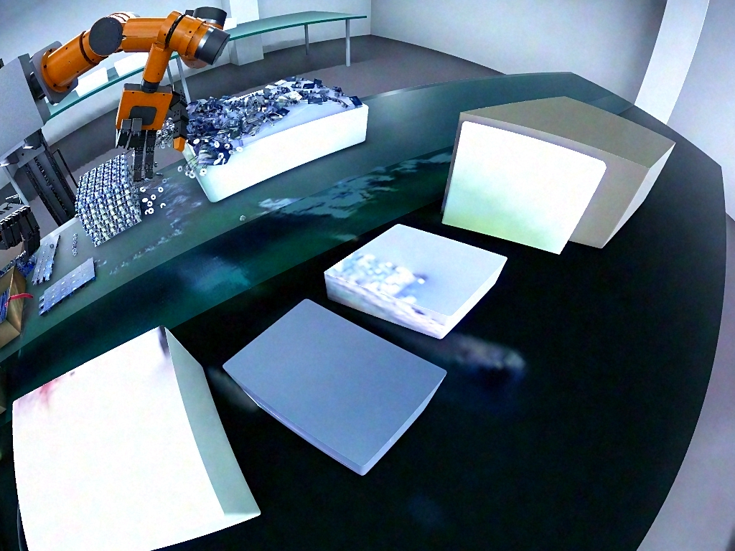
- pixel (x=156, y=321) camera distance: 55.9 centimeters.
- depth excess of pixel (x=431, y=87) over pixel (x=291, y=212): 59.2 centimeters.
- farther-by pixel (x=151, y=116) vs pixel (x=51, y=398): 30.8 centimeters.
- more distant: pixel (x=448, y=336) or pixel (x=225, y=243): Pixel (x=225, y=243).
